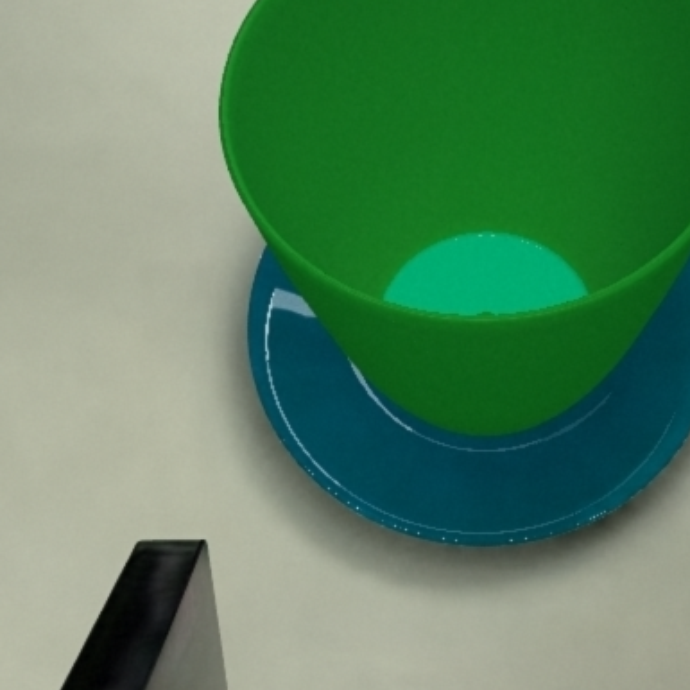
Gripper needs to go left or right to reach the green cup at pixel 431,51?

Left

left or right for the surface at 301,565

Left

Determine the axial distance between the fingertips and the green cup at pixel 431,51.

11.3 centimeters

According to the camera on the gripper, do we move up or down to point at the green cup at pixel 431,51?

Up

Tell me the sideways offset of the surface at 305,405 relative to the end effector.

Left: 3.9 centimeters

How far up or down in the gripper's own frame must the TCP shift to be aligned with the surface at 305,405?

Down: 3.2 centimeters

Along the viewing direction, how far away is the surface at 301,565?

23.0 centimeters

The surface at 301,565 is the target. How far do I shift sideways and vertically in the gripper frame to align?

Left: 3.9 centimeters, then down: 5.8 centimeters

